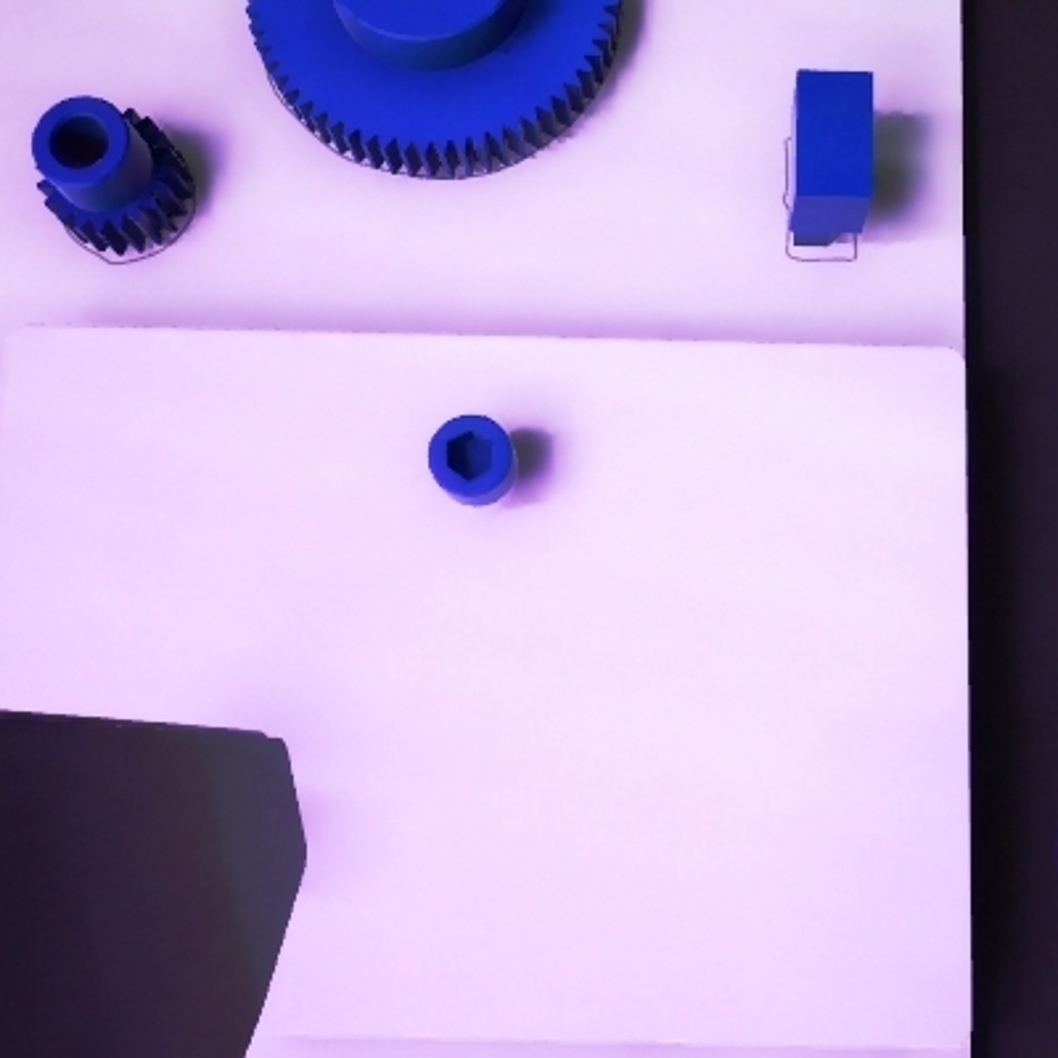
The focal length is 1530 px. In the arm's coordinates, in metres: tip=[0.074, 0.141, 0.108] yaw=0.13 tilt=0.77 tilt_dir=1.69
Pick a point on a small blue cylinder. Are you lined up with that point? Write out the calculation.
Small blue cylinder: pixel (469, 464)
Going straight down, the gripper lands at: (684, 806)
Gap right in the picture ≈ -0.032 m
Gap up in the picture ≈ 0.050 m
Picture right, in the arm's axes = (cos(yaw), sin(yaw)) = (cos(0.13), sin(0.13)) = (0.992, 0.130)
Picture up, in the arm's axes = (-sin(yaw), cos(yaw)) = (-0.130, 0.992)
Move = gap right * picture right + gap up * picture up = -0.032 * (0.992, 0.130) + 0.050 * (-0.130, 0.992) = (-0.038, 0.045) m
Goal = tip + move = (0.074, 0.141) + (-0.038, 0.045) = (0.036, 0.186) m
Distance to move = sqrt((-0.038)^2 + 0.045^2) = 0.059 m
Lined up (within 0.02 m)? 0.059 >= 0.02, so no
